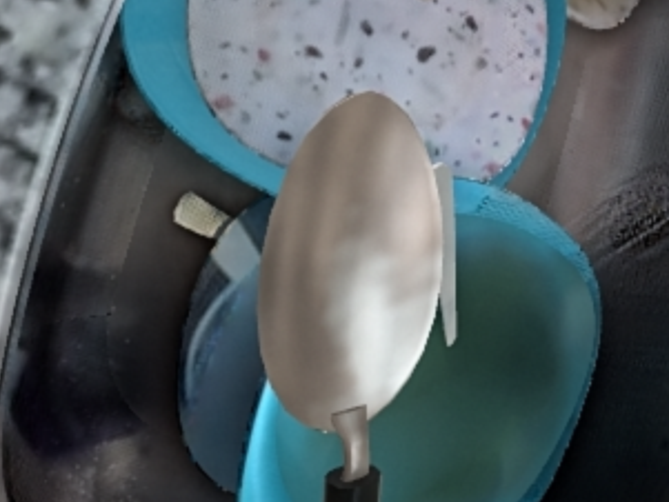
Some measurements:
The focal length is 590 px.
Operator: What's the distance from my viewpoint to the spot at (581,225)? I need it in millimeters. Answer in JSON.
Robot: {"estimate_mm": 370}
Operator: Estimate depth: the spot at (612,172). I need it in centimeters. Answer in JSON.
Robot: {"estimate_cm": 36.7}
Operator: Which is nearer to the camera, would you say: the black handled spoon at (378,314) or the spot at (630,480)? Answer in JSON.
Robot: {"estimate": "black handled spoon at (378,314)"}
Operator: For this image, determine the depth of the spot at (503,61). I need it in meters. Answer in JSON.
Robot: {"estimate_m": 0.296}
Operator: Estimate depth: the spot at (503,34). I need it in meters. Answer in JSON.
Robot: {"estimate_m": 0.296}
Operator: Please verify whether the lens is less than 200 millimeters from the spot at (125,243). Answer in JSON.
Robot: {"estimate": false}
